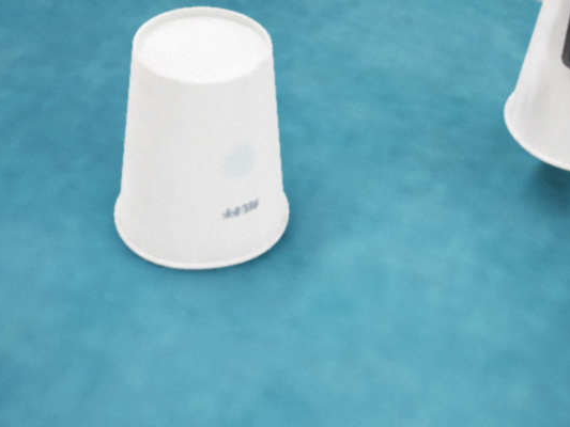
### Length of the straight line joining the white paper cup at 206,176 and the spot at 394,265? Roughly is fine. Tell me briefly.
Estimated: 9 cm.

### Tell me how far into the scene the spot at 552,410 sits, measured from the camera. Roughly is fine. Tell me briefly.
Close to 45 cm.

### What's the range from the camera to the white paper cup at 206,176? Roughly is fine. Tell me briefly.
Depth: 47 cm.

